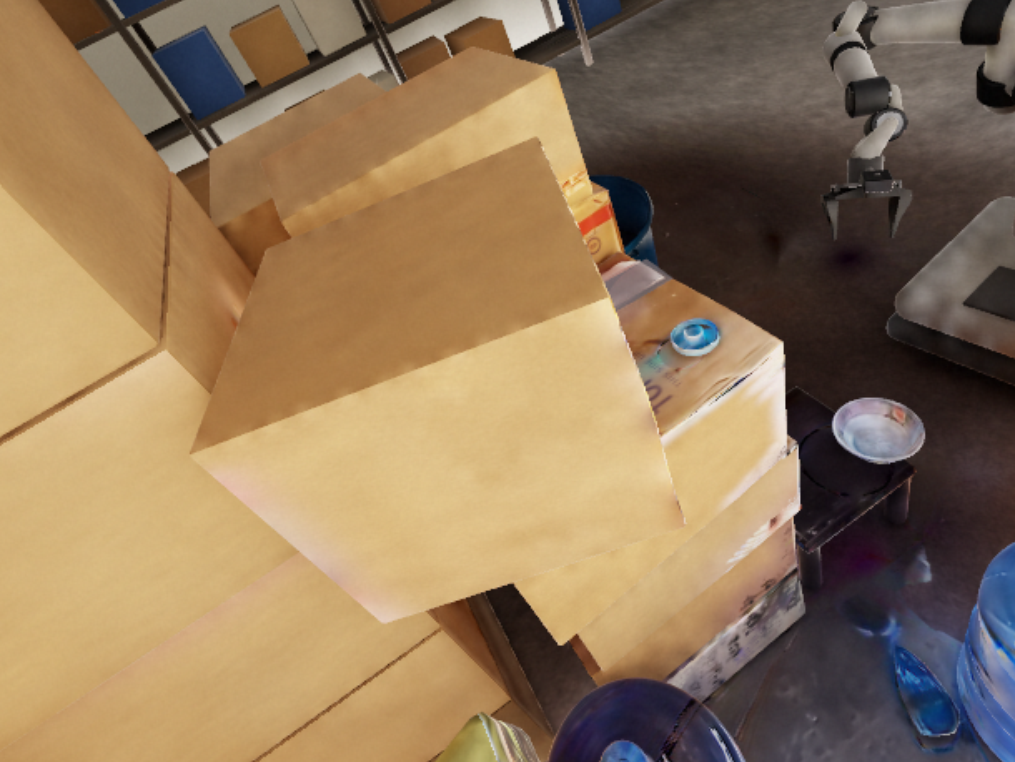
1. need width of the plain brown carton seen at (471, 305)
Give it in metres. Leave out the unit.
0.327
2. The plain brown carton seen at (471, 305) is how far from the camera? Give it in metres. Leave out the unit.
0.452
